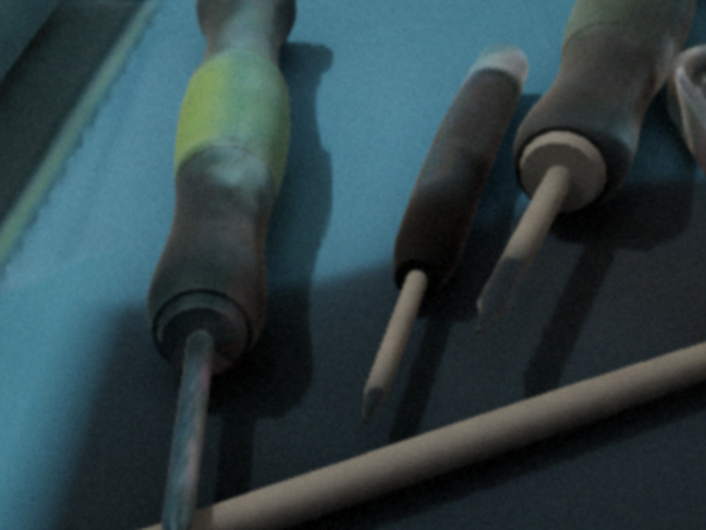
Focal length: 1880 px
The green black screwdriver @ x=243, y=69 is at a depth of 23.9 centimeters.
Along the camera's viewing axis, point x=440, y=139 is 23.6 centimeters out.
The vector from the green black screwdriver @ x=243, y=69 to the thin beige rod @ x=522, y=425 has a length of 7.4 centimeters.
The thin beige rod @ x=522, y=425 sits 18.5 centimeters from the camera.
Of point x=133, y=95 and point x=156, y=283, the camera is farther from point x=133, y=95.
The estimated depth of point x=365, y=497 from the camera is 17.8 centimeters.
